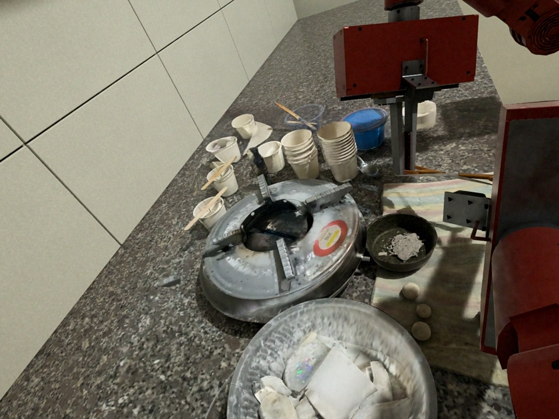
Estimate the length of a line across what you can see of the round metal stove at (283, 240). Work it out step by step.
Actual span ≈ 22.2 cm
Opposite edges: (199, 273), (360, 212)
Span in the image = √((360 − 199)² + (273 − 212)²) = 172 px
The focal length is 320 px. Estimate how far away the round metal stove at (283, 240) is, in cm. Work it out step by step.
Depth = focal length × actual span ÷ span in the image = 320 × 22.2 ÷ 172 = 41.3 cm
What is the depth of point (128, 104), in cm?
67.9
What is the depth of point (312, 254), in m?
0.375
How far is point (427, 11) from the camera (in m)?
1.102
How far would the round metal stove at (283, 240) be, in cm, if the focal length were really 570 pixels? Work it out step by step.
Depth = focal length × actual span ÷ span in the image = 570 × 22.2 ÷ 172 = 73.6 cm
